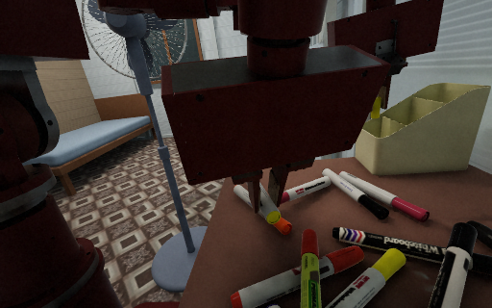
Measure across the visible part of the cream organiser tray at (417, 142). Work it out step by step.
Physical span ~ 15.2 cm
Opposite edges: (421, 89), (426, 172)
Apparent span = sqrt((426 - 421)**2 + (172 - 89)**2) = 83 px
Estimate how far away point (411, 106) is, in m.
0.394
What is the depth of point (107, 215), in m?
1.766
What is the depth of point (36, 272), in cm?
27.7
